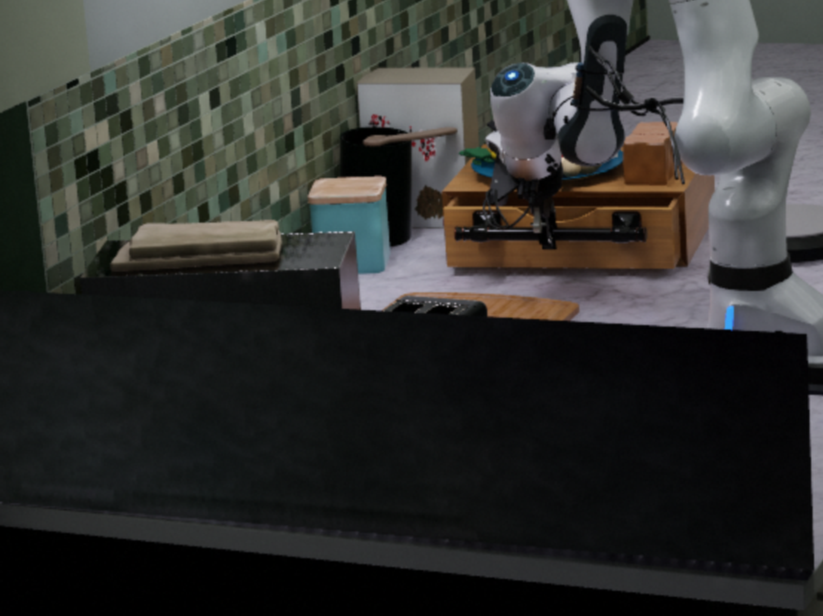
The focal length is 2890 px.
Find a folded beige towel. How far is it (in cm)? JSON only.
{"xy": [167, 244], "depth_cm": 395.0}
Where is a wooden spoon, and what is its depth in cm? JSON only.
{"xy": [412, 137], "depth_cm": 487.9}
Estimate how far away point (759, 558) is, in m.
3.498
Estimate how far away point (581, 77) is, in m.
4.295
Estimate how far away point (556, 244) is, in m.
4.683
